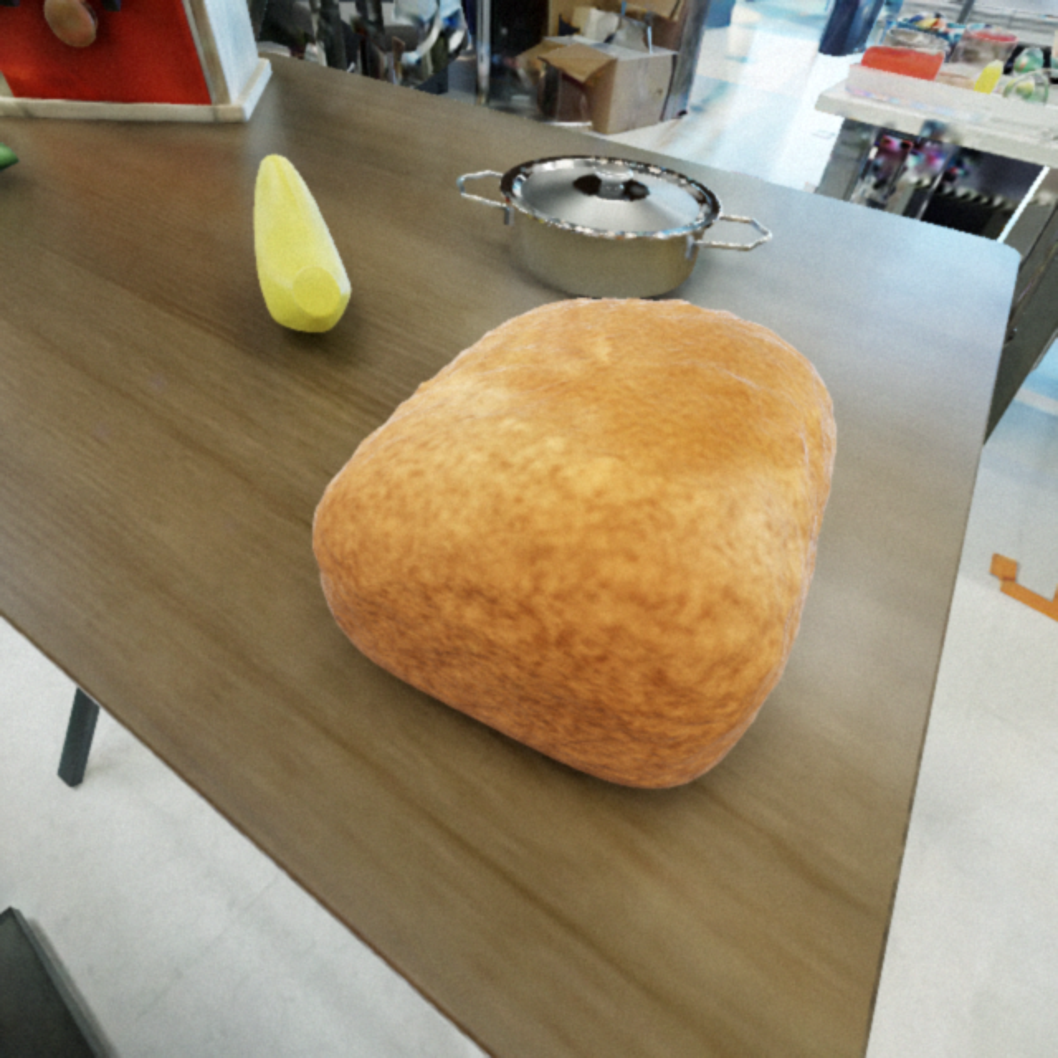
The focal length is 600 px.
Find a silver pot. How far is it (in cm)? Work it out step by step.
Location: (650, 262)
Opposite edges: (509, 227), (763, 227)
Size in pixels = 763 - 509 = 254 px
Actual size ≈ 11.5 cm
Distance = focal length × actual size / size in pixels = 600 × 11.5 / 254 = 27.2 cm
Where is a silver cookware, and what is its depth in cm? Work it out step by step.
Location: (567, 190)
Opposite edges: (510, 186), (710, 206)
Size in pixels = √((710 - 510)² + (206 - 186)²) = 201 px
Actual size ≈ 9.0 cm
Distance = focal length × actual size / size in pixels = 600 × 9.0 / 201 = 26.9 cm
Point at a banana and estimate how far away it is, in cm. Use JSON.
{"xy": [303, 262], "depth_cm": 20.5}
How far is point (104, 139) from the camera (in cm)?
36.0
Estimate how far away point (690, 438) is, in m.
0.093
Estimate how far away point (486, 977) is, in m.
0.099
